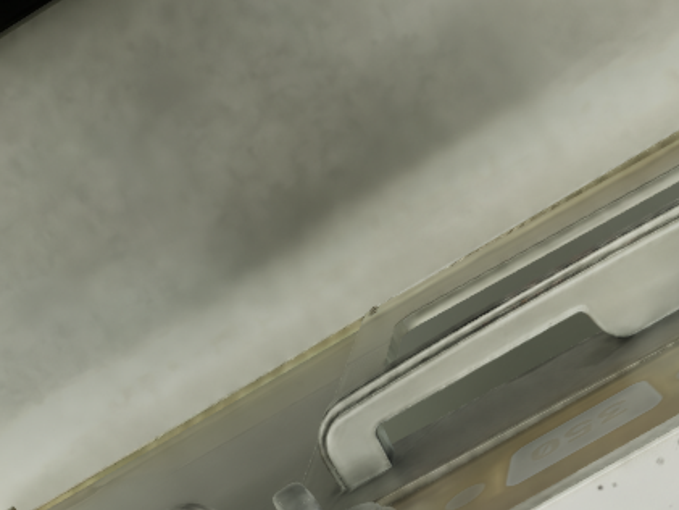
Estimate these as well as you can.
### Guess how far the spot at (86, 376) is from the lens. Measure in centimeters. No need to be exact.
Somewhere near 104 cm.

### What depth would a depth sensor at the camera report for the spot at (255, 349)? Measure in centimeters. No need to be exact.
103 cm.

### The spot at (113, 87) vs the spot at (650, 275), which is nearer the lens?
the spot at (650, 275)

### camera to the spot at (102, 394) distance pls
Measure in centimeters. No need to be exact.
Roughly 104 cm.

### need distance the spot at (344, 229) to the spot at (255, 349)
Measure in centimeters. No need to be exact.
They're about 11 cm apart.

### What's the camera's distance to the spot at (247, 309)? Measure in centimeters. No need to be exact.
Depth: 102 cm.

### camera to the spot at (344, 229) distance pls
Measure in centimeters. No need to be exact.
Estimated at 100 cm.

